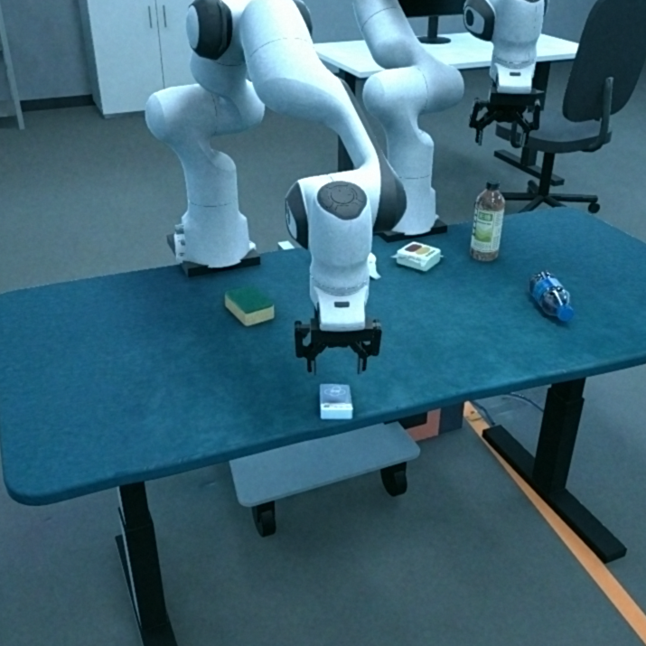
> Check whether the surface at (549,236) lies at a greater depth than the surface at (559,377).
yep
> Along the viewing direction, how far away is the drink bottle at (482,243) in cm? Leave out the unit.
177
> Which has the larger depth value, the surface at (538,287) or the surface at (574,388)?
surface at (574,388)
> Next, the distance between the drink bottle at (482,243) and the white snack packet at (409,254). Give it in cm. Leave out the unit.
17
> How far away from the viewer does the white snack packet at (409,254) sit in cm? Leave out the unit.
175
